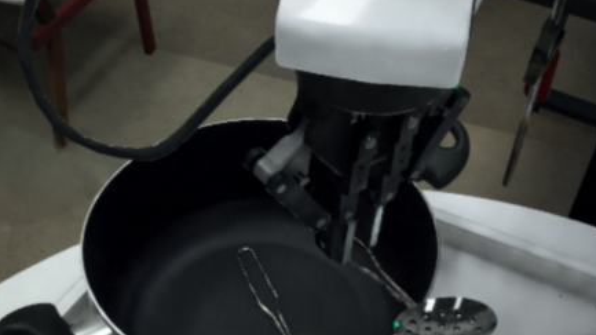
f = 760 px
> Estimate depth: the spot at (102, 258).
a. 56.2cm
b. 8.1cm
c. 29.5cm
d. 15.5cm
a. 56.2cm
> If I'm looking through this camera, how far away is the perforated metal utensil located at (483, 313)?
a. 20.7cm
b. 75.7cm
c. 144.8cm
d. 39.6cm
d. 39.6cm
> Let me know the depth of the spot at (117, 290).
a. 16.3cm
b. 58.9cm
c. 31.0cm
b. 58.9cm
